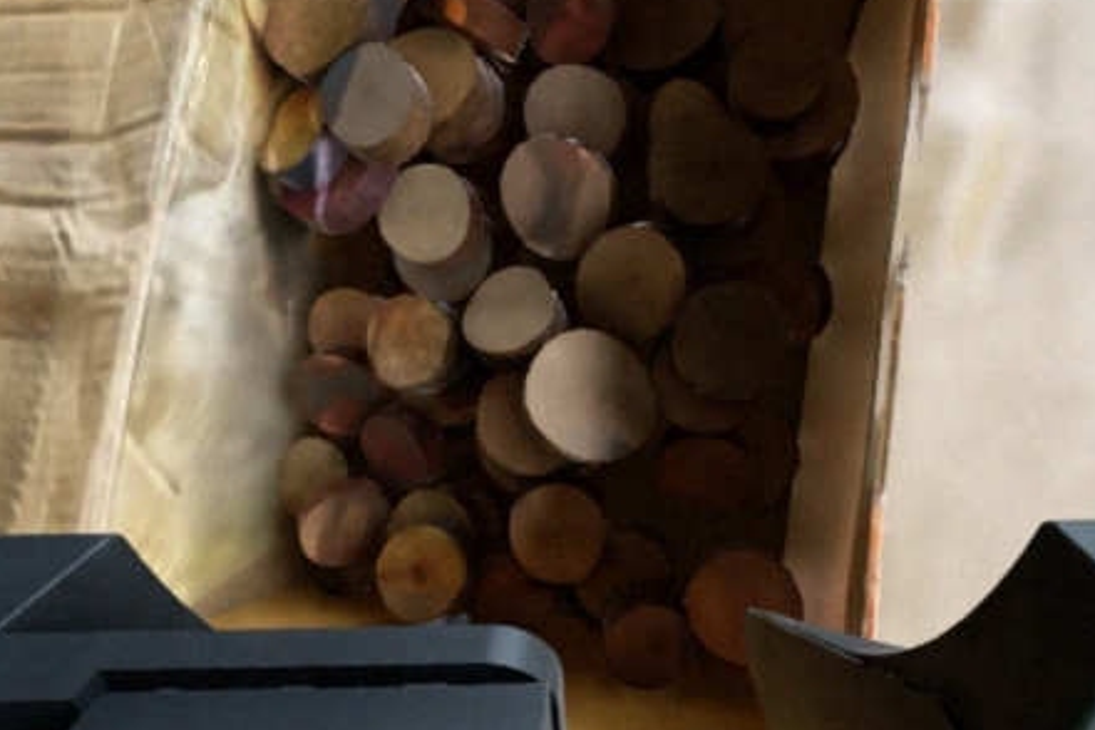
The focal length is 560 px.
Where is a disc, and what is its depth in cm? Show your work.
Pixel: (574, 540)
Endpoints: (509, 527), (608, 527)
Span in the image = 608 - 509 = 99 px
Actual span: about 5.2 cm
Depth = focal length * actual span / span in the image = 560 * 5.2 / 99 = 29.4 cm
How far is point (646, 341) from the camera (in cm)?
40.3
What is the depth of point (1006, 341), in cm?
20.9
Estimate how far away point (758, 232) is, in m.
0.285
